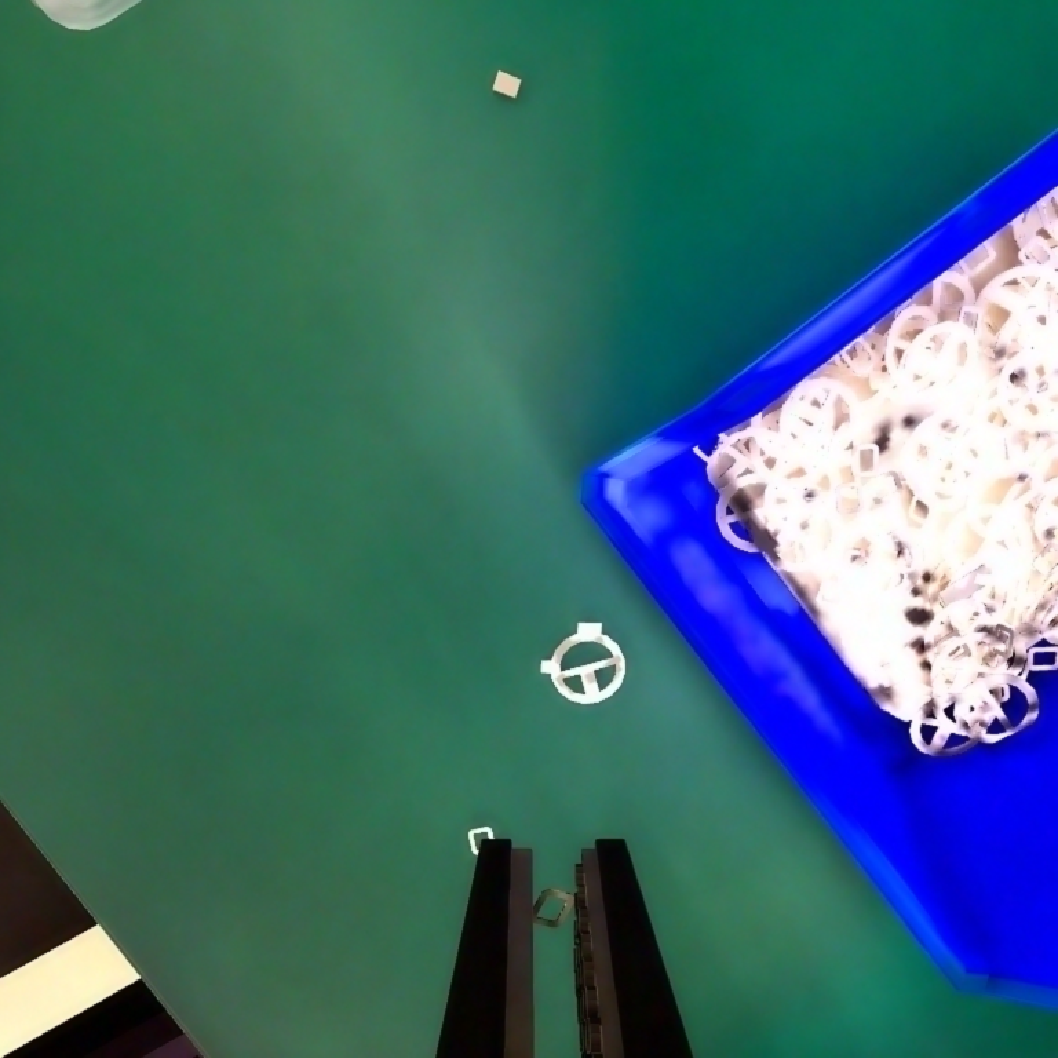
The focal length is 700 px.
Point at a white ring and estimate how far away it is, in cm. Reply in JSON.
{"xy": [593, 690], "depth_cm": 15.6}
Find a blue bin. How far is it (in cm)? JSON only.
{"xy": [976, 872], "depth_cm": 13.5}
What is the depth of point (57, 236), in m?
0.139
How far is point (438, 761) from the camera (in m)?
0.159
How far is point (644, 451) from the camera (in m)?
0.098
